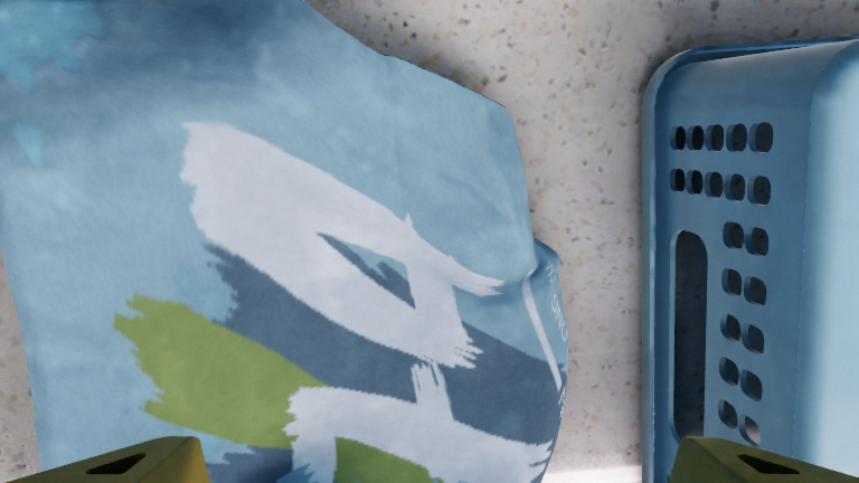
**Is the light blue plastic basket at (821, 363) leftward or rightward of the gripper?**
right

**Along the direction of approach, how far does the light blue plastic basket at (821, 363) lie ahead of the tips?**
4.8 cm

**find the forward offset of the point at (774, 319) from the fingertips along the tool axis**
6.4 cm

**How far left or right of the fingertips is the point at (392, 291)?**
left: 1.4 cm

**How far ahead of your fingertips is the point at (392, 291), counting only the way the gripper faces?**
9.1 cm

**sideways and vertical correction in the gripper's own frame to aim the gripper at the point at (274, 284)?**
left: 5.0 cm, down: 1.4 cm

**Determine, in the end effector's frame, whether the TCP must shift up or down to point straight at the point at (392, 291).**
down

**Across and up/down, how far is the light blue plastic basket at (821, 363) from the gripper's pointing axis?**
right: 9.9 cm, down: 1.8 cm

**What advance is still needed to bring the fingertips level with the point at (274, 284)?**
8.3 cm

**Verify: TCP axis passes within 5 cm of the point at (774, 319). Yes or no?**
no

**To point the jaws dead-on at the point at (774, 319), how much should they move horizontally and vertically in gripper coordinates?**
right: 9.5 cm, down: 1.4 cm

